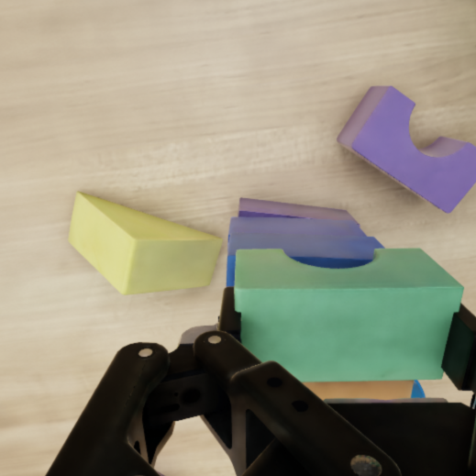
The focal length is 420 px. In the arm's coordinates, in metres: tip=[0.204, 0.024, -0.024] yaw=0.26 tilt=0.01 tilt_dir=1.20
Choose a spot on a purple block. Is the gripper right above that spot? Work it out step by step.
Purple block: pixel (291, 209)
Spot straight below the gripper: (320, 281)
Error right in the picture ~ -0.003 m
Error up in the picture ~ 0.011 m
Picture right, in the arm's axes = (cos(yaw), sin(yaw)) = (cos(0.26), sin(0.26)) = (0.966, 0.257)
Picture up, in the arm's axes = (-sin(yaw), cos(yaw)) = (-0.257, 0.966)
Move = error right * picture right + error up * picture up = -0.003 * (0.966, 0.257) + 0.011 * (-0.257, 0.966) = (-0.006, 0.010) m
New position = tip + move = (0.204, 0.024) + (-0.006, 0.010) = (0.198, 0.034) m
Length of the move = sqrt((-0.006)**2 + 0.010**2) = 0.012 m
Lined up (within 0.02 m)? 0.012 < 0.02, so yes
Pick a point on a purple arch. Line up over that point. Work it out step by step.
Purple arch: pixel (380, 114)
Spot straight below the gripper: (320, 281)
Error right in the picture ~ 0.041 m
Error up in the picture ~ 0.068 m
Picture right, in the arm's axes = (cos(yaw), sin(yaw)) = (cos(0.26), sin(0.26)) = (0.966, 0.257)
Picture up, in the arm's axes = (-sin(yaw), cos(yaw)) = (-0.257, 0.966)
Move = error right * picture right + error up * picture up = 0.041 * (0.966, 0.257) + 0.068 * (-0.257, 0.966) = (0.022, 0.076) m
New position = tip + move = (0.204, 0.024) + (0.022, 0.076) = (0.226, 0.100) m
Length of the move = sqrt(0.022**2 + 0.076**2) = 0.079 m
Lined up to begin with (within 0.02 m)? 0.079 >= 0.02, so no
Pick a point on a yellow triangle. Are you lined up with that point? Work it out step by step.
Yellow triangle: pixel (152, 261)
Spot straight below the gripper: (320, 281)
Error right in the picture ~ -0.090 m
Error up in the picture ~ -0.015 m (as if seen from straight overhead; perspective puts the point's pixel above the landing spot)
Picture right, in the arm's axes = (cos(yaw), sin(yaw)) = (cos(0.26), sin(0.26)) = (0.966, 0.257)
Picture up, in the arm's axes = (-sin(yaw), cos(yaw)) = (-0.257, 0.966)
Move = error right * picture right + error up * picture up = -0.090 * (0.966, 0.257) + (-0.015) * (-0.257, 0.966) = (-0.083, -0.038) m
New position = tip + move = (0.204, 0.024) + (-0.083, -0.038) = (0.121, -0.014) m
Length of the move = sqrt((-0.083)**2 + (-0.038)**2) = 0.091 m
Lined up (within 0.02 m)? 0.091 >= 0.02, so no
